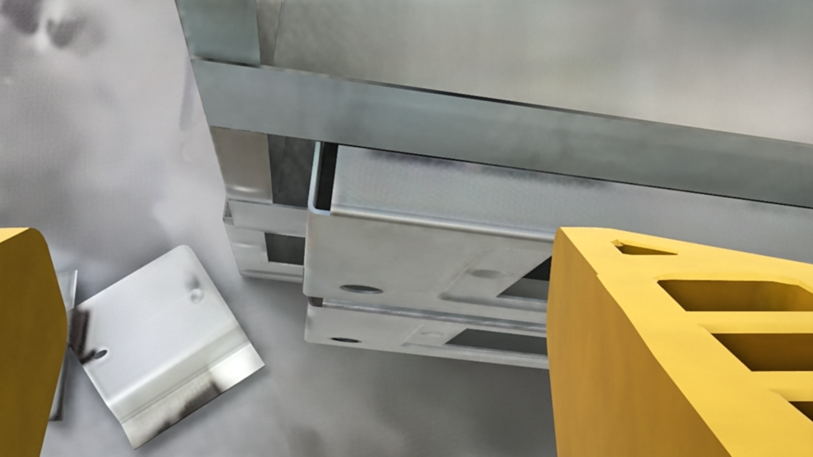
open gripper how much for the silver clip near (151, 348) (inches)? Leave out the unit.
2.4
